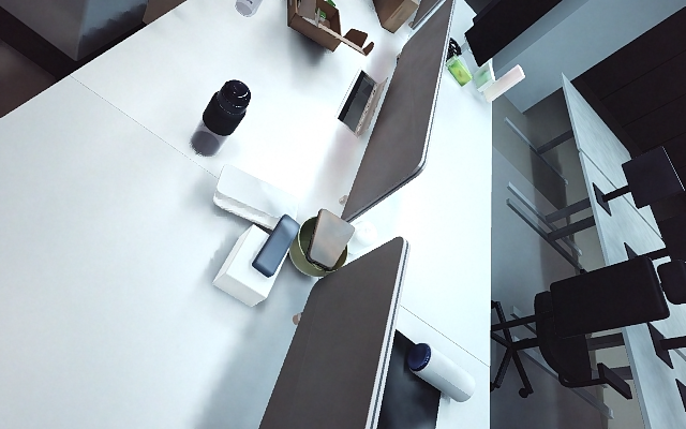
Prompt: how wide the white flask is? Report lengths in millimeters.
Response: 83 millimeters

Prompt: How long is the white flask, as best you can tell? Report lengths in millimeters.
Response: 201 millimeters

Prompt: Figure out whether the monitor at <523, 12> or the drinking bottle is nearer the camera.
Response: the drinking bottle

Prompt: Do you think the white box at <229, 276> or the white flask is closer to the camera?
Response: the white box

